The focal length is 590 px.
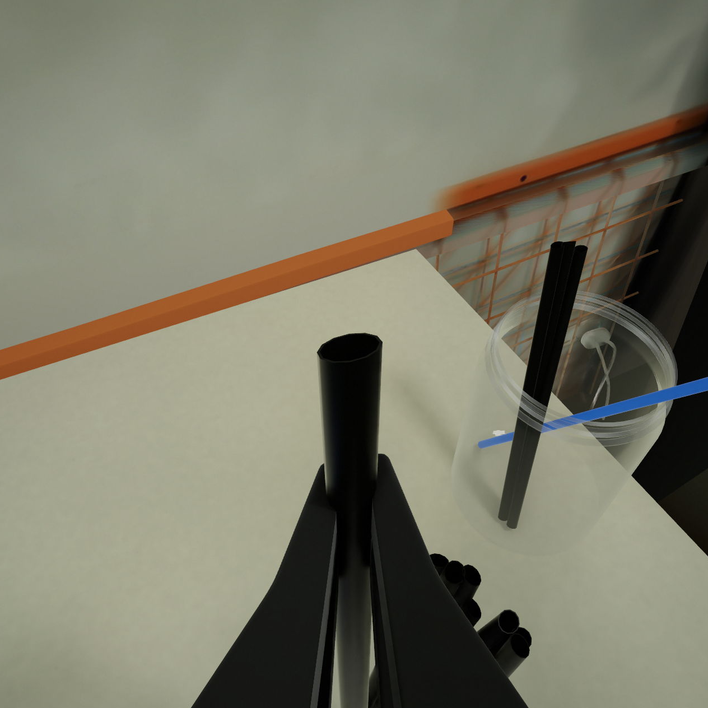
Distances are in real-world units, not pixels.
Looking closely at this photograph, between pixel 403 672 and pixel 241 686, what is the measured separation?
1.9cm

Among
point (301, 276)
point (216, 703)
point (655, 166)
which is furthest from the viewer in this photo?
point (655, 166)

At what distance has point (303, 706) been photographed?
0.220 ft

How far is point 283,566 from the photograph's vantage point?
0.289ft

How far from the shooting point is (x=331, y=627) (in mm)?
106

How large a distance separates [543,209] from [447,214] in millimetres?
161

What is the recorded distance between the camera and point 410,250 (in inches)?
29.63

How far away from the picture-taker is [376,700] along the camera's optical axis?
0.337 metres

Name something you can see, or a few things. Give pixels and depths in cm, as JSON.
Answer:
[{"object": "black straw", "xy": [506, 621], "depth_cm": 24.4}, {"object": "blue straw", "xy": [647, 400], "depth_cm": 35.7}]

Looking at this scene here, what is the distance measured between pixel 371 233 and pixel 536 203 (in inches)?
9.95

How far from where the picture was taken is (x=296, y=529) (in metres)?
0.096

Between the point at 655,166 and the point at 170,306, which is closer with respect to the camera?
the point at 170,306

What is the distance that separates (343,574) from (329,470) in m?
0.033

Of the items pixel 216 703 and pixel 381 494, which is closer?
pixel 216 703

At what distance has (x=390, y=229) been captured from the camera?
2.377 feet

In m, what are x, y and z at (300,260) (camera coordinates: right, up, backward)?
(-0.062, 0.108, -0.687)

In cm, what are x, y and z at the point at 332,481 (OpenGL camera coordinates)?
(-0.3, -2.1, -9.5)

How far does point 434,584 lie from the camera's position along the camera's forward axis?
8.1 centimetres
